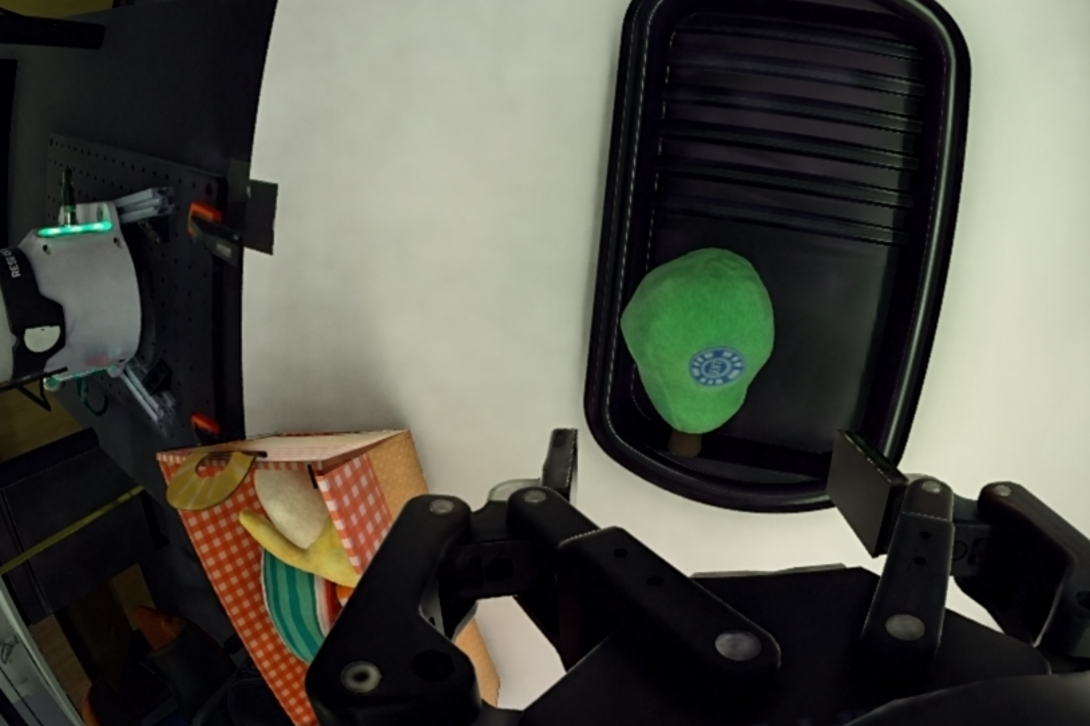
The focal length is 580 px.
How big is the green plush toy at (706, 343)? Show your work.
Physical size ≈ 7.1 cm
Edge pixels: (674, 260), (734, 413)
Size in pixels = √((734 − 674)² + (413 − 260)²) = 164 px
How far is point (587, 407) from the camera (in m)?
0.268
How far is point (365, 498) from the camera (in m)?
0.268
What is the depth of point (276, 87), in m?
0.333
